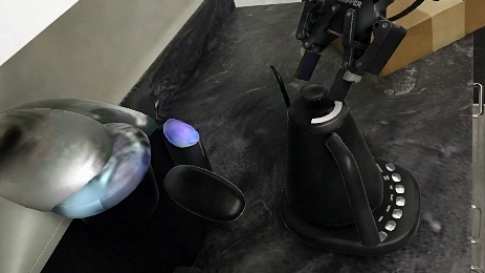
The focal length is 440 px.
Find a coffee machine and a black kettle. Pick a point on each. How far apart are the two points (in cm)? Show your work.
Coffee machine: pixel (35, 193), depth ≈ 43.1 cm
Black kettle: pixel (316, 190), depth ≈ 56.9 cm
Difference in the image plane ≈ 32.1 cm
Depth difference = 56.9 - 43.1 = 13.8 cm
Straight-line distance = sqrt(difference in the image plane^2 + depth difference^2) = sqrt(32.1^2 + 13.8^2) = 34.9 cm
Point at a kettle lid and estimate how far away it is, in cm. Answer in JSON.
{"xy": [302, 117], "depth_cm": 54.7}
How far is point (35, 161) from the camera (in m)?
0.441
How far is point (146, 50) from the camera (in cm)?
97.9
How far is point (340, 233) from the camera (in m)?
0.590
